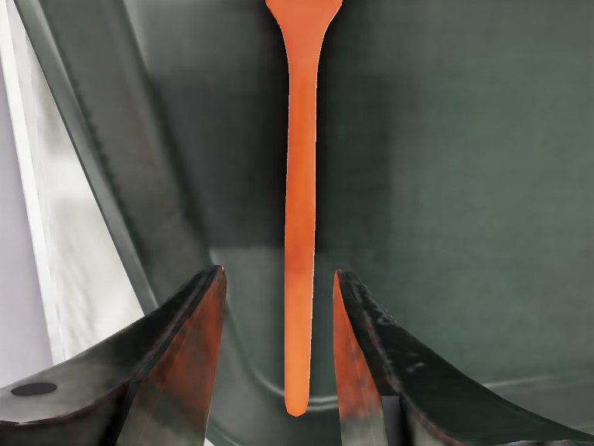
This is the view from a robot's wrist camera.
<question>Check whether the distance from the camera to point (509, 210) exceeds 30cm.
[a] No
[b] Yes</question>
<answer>a</answer>
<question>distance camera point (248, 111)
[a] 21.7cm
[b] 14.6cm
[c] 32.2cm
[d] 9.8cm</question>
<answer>b</answer>
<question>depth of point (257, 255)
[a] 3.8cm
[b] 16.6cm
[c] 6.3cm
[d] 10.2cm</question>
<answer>b</answer>
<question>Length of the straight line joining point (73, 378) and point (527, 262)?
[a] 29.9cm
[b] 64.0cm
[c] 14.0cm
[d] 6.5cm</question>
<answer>c</answer>
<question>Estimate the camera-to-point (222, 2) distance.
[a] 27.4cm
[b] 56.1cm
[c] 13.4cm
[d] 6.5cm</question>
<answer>c</answer>
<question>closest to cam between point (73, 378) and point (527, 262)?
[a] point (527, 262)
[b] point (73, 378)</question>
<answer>b</answer>
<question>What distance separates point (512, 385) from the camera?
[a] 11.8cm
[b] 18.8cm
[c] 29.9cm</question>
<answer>b</answer>
